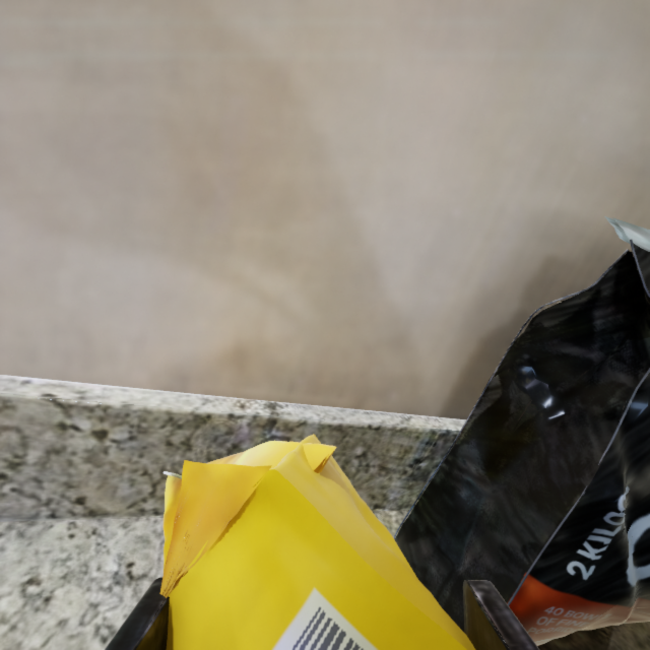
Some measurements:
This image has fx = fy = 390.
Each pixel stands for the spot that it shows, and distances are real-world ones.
The spot at 540,107 and the spot at 296,535 sit about 30 cm from each other.
The distance between the lens and the spot at 125,188 is 21 cm.
The depth of the spot at 129,471 is 27 cm.
The 3D distance between the spot at 35,399 and the spot at 129,471 comes to 8 cm.
The direct distance between the spot at 125,188 and the spot at 599,238 works out to 37 cm.
Looking at the spot at 35,399 and the spot at 599,238, what sits nearer the lens is the spot at 35,399.
